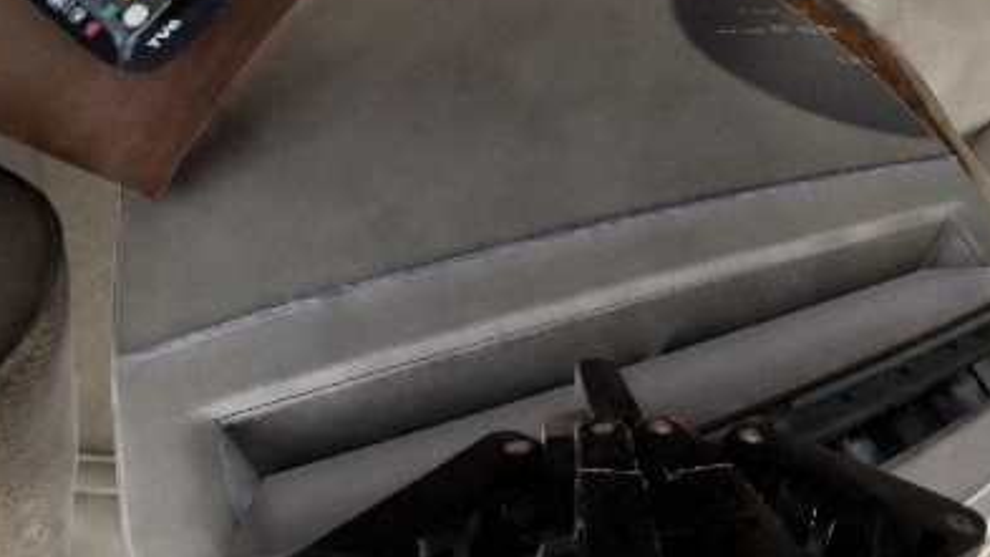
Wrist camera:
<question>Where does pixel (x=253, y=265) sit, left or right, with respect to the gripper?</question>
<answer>left</answer>
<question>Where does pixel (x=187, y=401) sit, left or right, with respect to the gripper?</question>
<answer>left</answer>
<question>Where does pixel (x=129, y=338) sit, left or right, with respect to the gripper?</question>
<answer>left</answer>
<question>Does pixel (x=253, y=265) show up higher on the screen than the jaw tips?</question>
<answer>yes</answer>
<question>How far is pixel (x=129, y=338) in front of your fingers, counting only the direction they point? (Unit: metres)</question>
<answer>0.04 m</answer>
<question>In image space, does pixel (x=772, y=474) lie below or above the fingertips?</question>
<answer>below</answer>
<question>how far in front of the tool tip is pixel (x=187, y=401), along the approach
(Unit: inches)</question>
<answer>1 in</answer>
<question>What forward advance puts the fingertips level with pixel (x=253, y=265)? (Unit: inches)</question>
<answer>3 in</answer>
